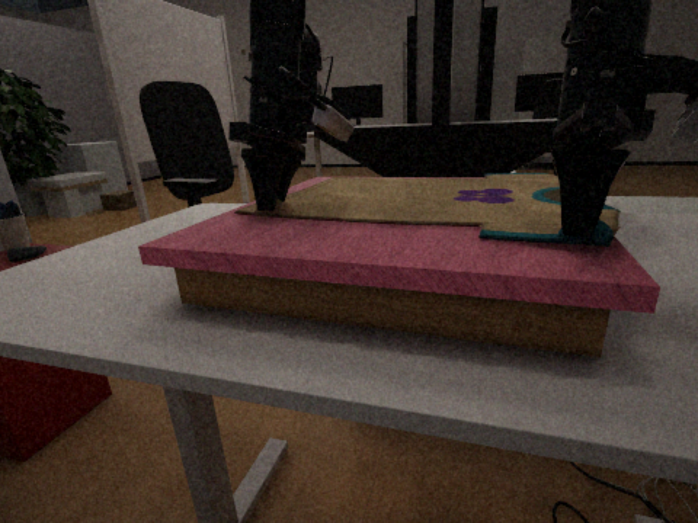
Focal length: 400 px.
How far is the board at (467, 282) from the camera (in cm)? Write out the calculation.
Actual size ≈ 44.3 cm
Endpoints: (139, 250), (657, 302)
Apparent size = sqrt((657 - 139)^2 + (302 - 250)^2) = 521 px
Depth = focal length * actual size / apparent size = 400 * 44.3 / 521 = 34.0 cm
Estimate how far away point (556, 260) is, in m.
0.315
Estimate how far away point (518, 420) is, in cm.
25.5
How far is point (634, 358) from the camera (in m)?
0.311
